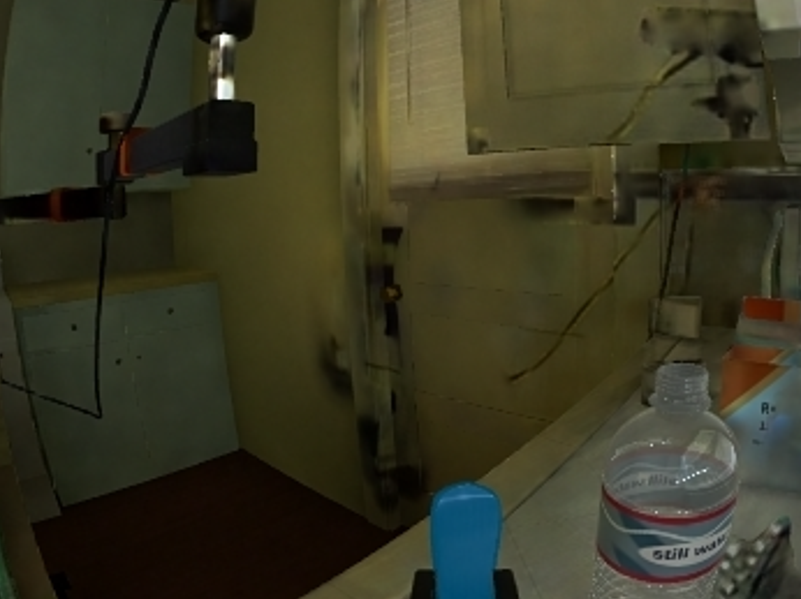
1. Estimate depth: the water bottle at (647, 542).
A: 7.5 cm
B: 20.3 cm
C: 12.3 cm
B
2. On which side, left or right, of the fingers is the water bottle at (647, 542)?
A: right
B: left
A
